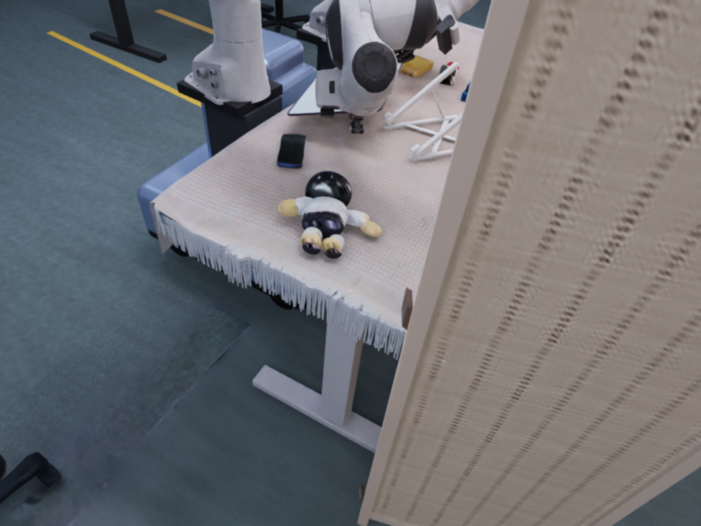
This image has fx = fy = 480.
the depth at the folding stand at (417, 153)?
106.9 cm
Estimate how far from the lens the doll at (316, 224) is.
84.8 cm
Tell me the distance from the viewpoint to the black block at (290, 153).
103.4 cm
Looking at this photo, what's the depth of the office chair at (34, 462)?
121.5 cm
How far into the scene is the point at (686, 343), counting from the camera?
57.0 cm
Estimate the camera's range to the point at (486, 94).
40.8 cm
How far is the point at (653, 195) from me, looking through this camera?
45.1 cm
The point at (473, 318) is less than 30 cm from camera, true? True or false?
false
